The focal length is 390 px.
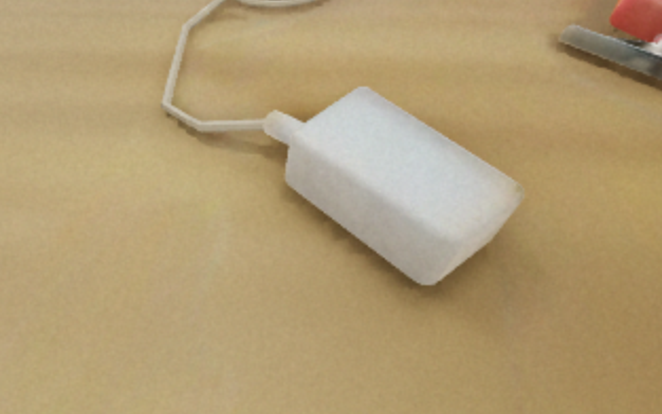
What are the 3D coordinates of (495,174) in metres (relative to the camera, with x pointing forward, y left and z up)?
(0.134, -0.045, 0.012)

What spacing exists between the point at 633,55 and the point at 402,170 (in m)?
0.154

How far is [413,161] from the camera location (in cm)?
13.1

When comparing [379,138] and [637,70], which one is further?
[637,70]

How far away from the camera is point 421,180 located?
0.416ft

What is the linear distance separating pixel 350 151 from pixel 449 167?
1.12 inches

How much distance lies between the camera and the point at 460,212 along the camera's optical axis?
122 mm

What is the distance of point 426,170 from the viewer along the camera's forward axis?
130 millimetres

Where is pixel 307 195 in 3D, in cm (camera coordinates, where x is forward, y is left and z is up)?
(14.3, 0.9, 0.6)

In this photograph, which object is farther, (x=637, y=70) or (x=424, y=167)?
(x=637, y=70)

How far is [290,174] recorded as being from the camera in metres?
0.142

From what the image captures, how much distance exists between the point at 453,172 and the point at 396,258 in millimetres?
31

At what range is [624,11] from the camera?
0.243 meters

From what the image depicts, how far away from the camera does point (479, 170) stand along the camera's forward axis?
0.134 m

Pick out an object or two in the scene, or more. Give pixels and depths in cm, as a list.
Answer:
- white charger [364, 148]: 13.1 cm

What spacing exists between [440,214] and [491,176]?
2.4cm

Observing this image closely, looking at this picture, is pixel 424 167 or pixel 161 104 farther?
pixel 161 104

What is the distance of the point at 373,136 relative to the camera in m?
0.136
